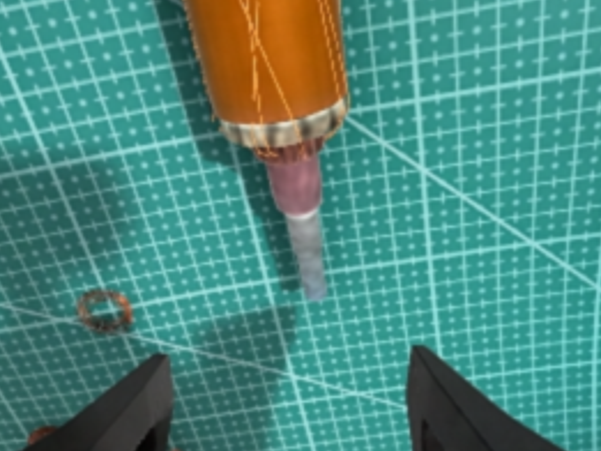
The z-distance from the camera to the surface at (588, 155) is 15 centimeters.
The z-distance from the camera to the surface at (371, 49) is 14 centimeters.
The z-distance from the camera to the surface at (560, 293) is 18 centimeters.
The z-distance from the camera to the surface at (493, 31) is 13 centimeters.
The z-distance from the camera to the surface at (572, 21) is 13 centimeters.
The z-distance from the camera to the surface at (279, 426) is 20 centimeters.
